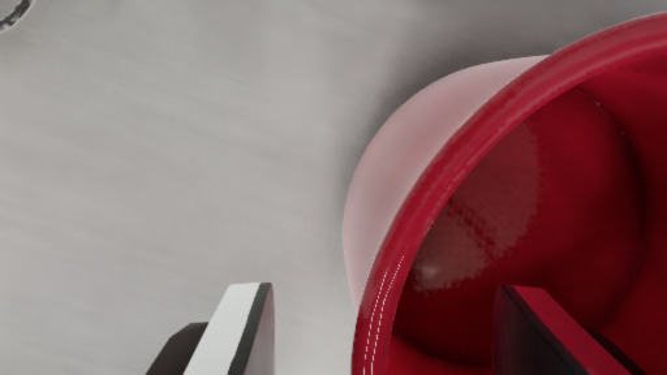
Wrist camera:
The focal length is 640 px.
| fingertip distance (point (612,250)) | 9 cm. |
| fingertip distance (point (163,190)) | 7 cm. |
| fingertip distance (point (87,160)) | 9 cm. |
